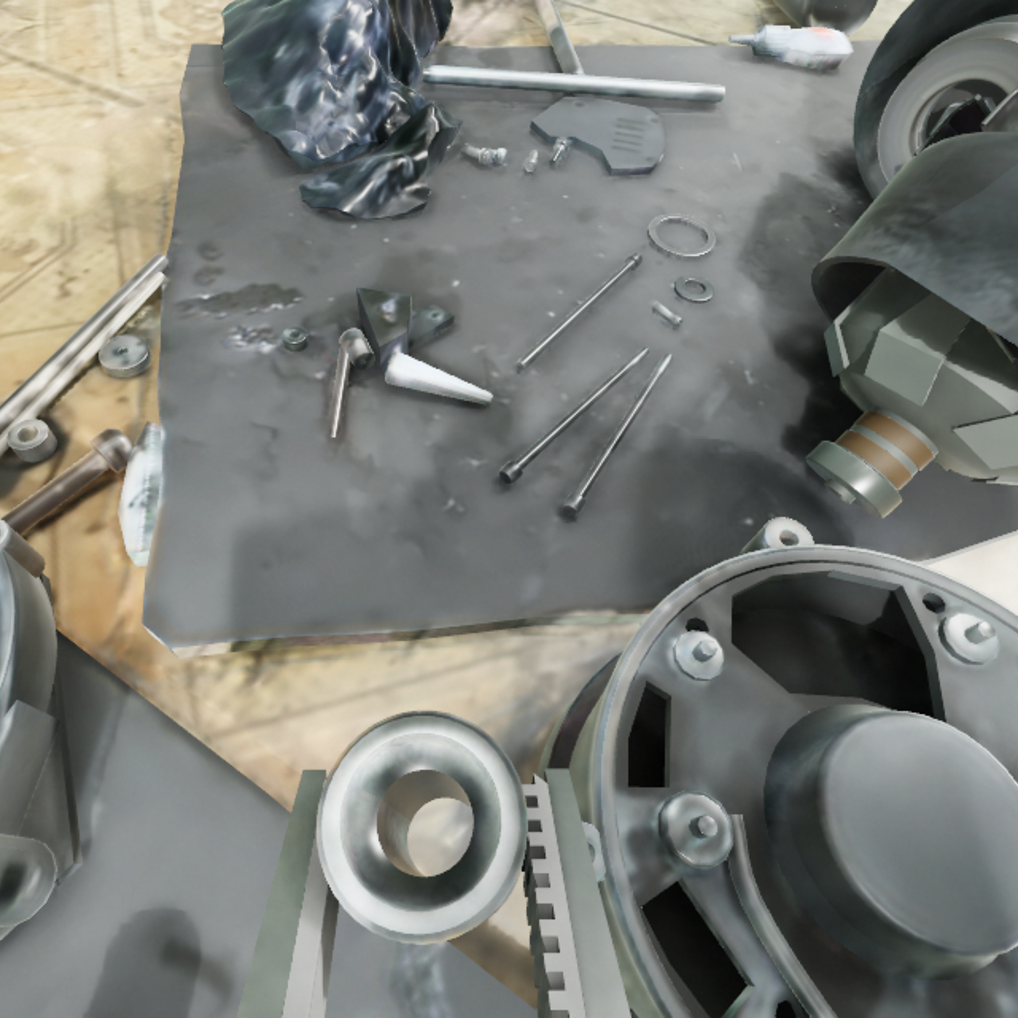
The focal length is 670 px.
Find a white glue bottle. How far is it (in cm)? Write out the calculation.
Pixel: (823, 53)
Opposite edges: (787, 43), (852, 53)
Span in pixels = sqrt((852 - 787)^2 + (53 - 43)^2) = 66 px
Actual span ≈ 4.5 cm
Depth = focal length * actual span / span in pixels = 670 * 4.5 / 66 = 45.7 cm
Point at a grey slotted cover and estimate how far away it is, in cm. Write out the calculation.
Pixel: (643, 150)
Opposite edges: (531, 123), (664, 148)
Span in pixels = sqrt((664 - 531)^2 + (148 - 123)^2) = 135 px
Actual span ≈ 8.2 cm
Depth = focal length * actual span / span in pixels = 670 * 8.2 / 135 = 40.7 cm
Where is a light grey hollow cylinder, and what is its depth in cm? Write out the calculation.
Pixel: (460, 899)
Opposite edges: (316, 827), (528, 827)
Span in pixels = 528 - 316 = 212 px
Actual span ≈ 2.6 cm
Depth = focal length * actual span / span in pixels = 670 * 2.6 / 212 = 8.2 cm
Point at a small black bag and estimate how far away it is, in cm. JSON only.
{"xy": [377, 198], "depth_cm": 35.8}
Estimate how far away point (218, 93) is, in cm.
42.2
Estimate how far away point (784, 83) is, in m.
0.464
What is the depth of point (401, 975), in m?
0.185
